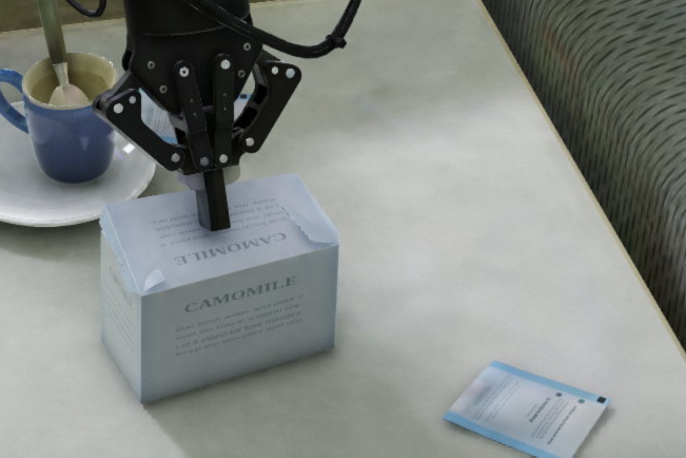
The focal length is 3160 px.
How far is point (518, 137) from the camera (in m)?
2.166
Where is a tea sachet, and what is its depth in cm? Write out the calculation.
Location: (506, 405)
Edges: (463, 391), (588, 433)
Size in pixels = √((588 − 463)² + (433 − 391)²) = 132 px
True size ≈ 8.2 cm
Distance = focal length × true size / size in pixels = 3160 × 8.2 / 132 = 196.3 cm
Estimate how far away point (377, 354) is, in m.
1.969
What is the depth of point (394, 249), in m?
2.056
